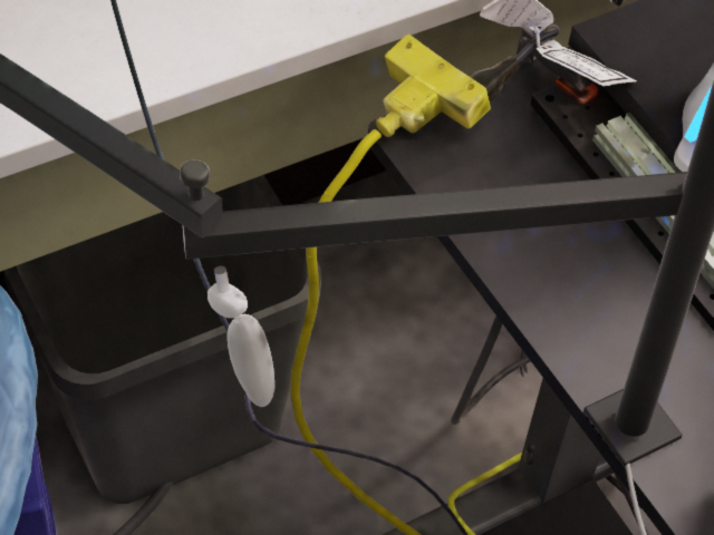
1. is the camera less than 3 m away from the yellow cord seen at (343, 178)
(yes/no)
Yes.
2. is the camera less than 0.7 m away from point (428, 124)
(yes/no)
No.
3. is the camera less than 0.99 m away from point (447, 391)
(yes/no)
No.
4. is the camera less than 0.9 m away from point (713, 19)
(yes/no)
No.
5. is the camera less than 1 m away from point (145, 319)
(yes/no)
No.
